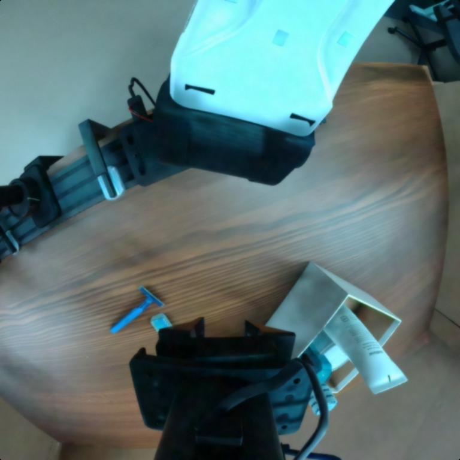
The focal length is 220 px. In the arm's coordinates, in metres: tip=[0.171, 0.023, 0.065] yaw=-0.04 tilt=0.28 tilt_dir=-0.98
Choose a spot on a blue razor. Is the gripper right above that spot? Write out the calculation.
Blue razor: at (121, 322)
Going straight down, the gripper lands at: (213, 272)
Error right in the picture ≈ -0.146 m
Error up in the picture ≈ -0.076 m
Picture right, in the arm's axes = (cos(yaw), sin(yaw)) = (cos(-0.04), sin(-0.04)) = (0.999, -0.040)
Picture up, in the arm's axes = (-sin(yaw), cos(yaw)) = (0.040, 0.999)
Move = error right × picture right + error up × picture up = -0.146 × (0.999, -0.040) + (-0.076) × (0.040, 0.999) = (-0.149, -0.070) m
Target = tip + move = (0.171, 0.023) + (-0.149, -0.070) = (0.022, -0.047) m
Distance to move = √((-0.149)² + (-0.070)²) = 0.165 m
Lined up (within 0.02 m)? 0.165 ≥ 0.02, so no
